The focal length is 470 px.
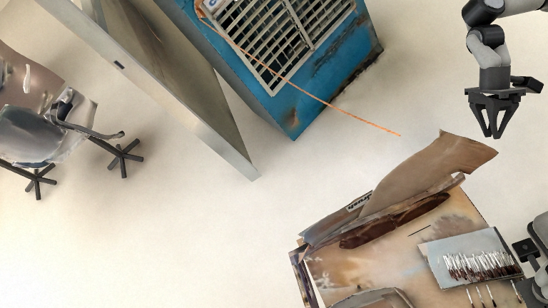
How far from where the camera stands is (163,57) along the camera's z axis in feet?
6.776

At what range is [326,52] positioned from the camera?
221.8 cm

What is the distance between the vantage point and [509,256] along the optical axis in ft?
3.738

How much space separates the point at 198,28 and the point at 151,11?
29.07 inches

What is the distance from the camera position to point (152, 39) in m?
2.052

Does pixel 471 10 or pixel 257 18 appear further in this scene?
pixel 257 18

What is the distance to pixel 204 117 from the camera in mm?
2135

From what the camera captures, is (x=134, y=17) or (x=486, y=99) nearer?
(x=486, y=99)

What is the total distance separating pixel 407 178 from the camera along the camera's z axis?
1244 millimetres

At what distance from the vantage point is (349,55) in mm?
2352

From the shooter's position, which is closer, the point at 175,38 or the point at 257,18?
the point at 257,18

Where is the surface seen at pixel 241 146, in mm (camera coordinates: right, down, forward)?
(-171, -39, 2478)

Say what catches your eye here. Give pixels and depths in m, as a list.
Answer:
- large brown cardboard sheet (452, 150): 1.183 m
- dark brown bar (410, 214): 1.266 m
- grey holder slab (471, 242): 1.185 m
- printed cardboard sheet (321, 231): 1.279 m
- office chair (38, 132): 2.216 m

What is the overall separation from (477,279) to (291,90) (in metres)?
1.284

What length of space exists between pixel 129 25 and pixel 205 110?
526 mm

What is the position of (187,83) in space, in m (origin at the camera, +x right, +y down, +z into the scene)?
(-0.402, -0.326, 2.182)

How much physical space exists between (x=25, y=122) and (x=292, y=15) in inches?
51.74

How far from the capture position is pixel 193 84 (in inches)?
89.28
